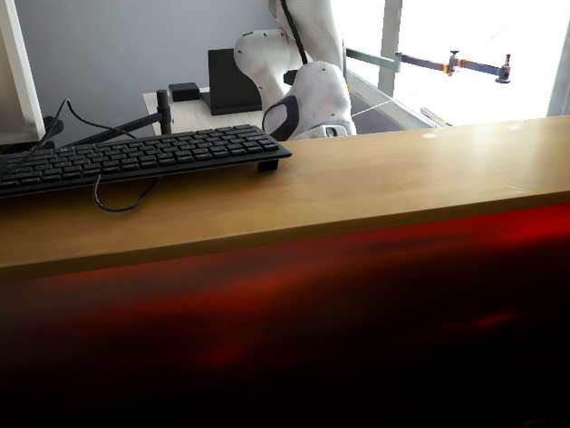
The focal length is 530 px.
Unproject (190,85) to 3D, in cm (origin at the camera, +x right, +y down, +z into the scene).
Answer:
(-40.9, -55.7, 227.8)

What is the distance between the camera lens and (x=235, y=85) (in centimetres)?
203.7

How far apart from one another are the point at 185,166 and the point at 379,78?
173.7 cm

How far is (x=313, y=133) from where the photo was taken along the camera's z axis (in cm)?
80.5

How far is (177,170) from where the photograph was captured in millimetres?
539

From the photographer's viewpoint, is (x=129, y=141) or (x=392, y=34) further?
(x=392, y=34)

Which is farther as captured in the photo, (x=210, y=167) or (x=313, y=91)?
(x=313, y=91)

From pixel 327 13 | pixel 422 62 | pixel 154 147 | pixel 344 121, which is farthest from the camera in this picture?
pixel 422 62

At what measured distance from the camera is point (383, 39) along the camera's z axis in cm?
205.3

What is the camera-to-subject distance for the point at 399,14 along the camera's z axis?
191.7cm

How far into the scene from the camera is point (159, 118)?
1659 mm

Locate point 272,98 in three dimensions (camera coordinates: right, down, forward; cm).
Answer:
(-3.3, -30.2, 137.2)

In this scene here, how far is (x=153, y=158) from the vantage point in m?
0.56

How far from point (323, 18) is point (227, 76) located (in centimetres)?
111.3

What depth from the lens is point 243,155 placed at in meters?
0.57

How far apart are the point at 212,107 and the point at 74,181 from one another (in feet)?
5.25

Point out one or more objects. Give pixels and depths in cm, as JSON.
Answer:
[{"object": "small black box", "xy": [187, 88], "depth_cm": 224.1}]

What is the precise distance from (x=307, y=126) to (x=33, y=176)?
47.0 centimetres
